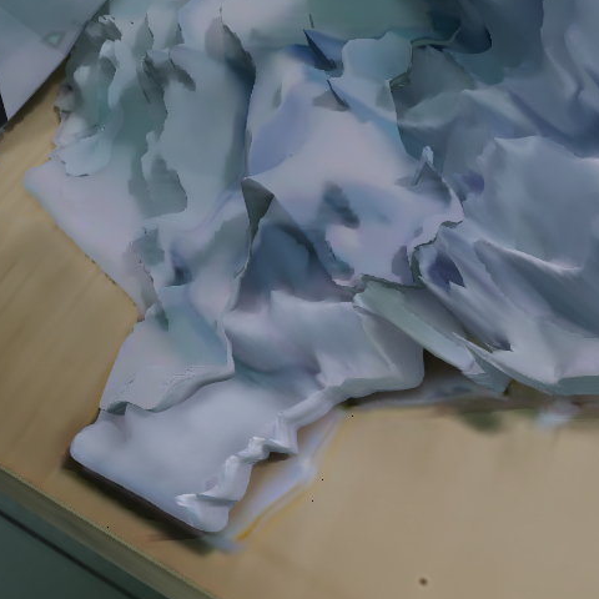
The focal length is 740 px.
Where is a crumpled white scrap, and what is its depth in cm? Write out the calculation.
Pixel: (315, 363)
Opposite edges: (177, 518), (374, 281)
Span in pixels = sqrt((374 - 177)**2 + (518 - 281)**2) = 308 px
Physical span ~ 10.5 cm
Distance from the camera = focal length * physical span / span in pixels = 740 * 10.5 / 308 = 25.2 cm
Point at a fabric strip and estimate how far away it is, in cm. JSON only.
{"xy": [36, 5], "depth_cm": 37.9}
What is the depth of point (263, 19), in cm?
29.7
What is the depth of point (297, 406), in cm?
26.5
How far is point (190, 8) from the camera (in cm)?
31.1
